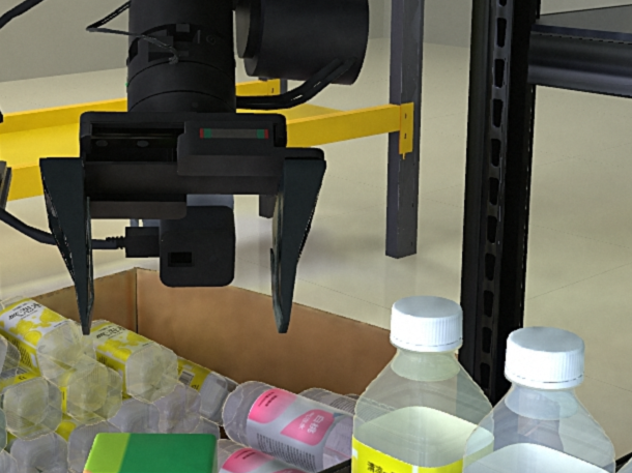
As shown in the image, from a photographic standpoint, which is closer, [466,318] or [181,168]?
[181,168]

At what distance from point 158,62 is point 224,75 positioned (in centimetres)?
3.5

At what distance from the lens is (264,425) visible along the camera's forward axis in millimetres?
1005

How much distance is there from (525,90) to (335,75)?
16.7 centimetres

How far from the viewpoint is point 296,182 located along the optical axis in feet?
1.92

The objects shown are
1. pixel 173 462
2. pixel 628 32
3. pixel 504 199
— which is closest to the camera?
pixel 173 462

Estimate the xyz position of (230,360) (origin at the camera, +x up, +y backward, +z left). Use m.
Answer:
(-0.146, -1.432, 0.101)

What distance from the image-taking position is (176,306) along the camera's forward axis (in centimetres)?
146.2

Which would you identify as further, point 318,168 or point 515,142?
point 515,142

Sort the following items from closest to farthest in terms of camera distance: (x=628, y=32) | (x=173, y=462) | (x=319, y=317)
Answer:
1. (x=173, y=462)
2. (x=628, y=32)
3. (x=319, y=317)

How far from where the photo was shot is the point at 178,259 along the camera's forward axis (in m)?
0.70

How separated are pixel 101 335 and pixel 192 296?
0.15 metres

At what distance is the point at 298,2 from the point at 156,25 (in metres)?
0.08

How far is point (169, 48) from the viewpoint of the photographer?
1.941ft

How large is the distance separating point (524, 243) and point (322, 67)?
0.781 feet

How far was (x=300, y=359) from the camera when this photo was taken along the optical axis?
1.37m

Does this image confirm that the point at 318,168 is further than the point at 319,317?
No

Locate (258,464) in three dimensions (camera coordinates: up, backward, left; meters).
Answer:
(-0.184, -0.987, 0.047)

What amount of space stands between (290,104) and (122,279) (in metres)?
0.84

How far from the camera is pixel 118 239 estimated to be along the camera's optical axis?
0.68m

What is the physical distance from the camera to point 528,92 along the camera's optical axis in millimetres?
774

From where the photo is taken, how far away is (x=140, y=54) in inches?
24.47

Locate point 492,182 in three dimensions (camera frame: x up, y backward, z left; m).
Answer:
(0.034, -0.782, -0.112)
